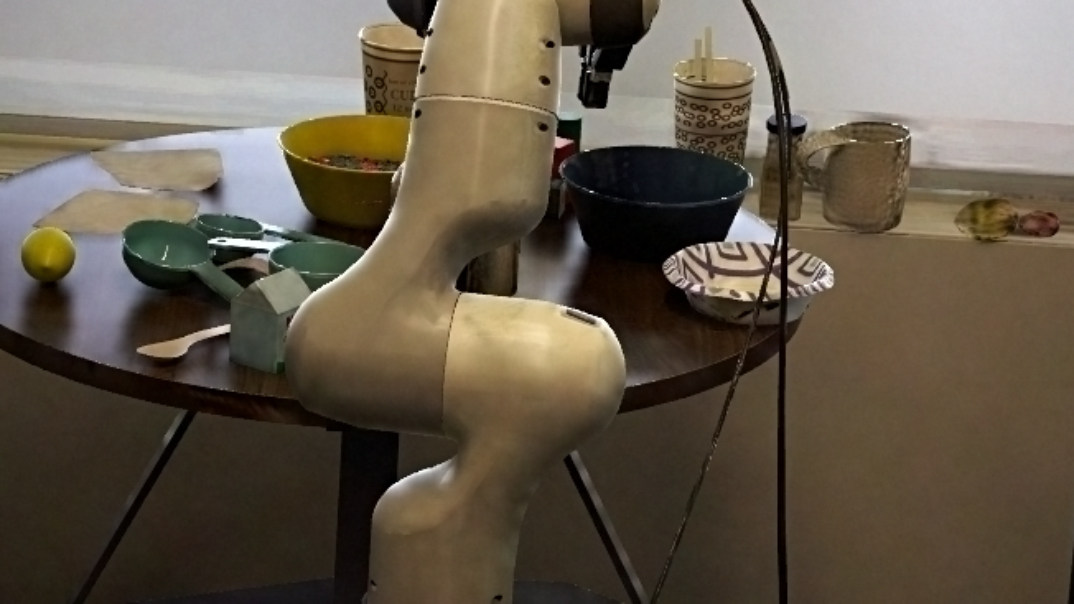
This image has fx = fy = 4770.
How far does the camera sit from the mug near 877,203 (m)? I'd say 4.97 metres.
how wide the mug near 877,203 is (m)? Around 0.11 metres, I'd say.
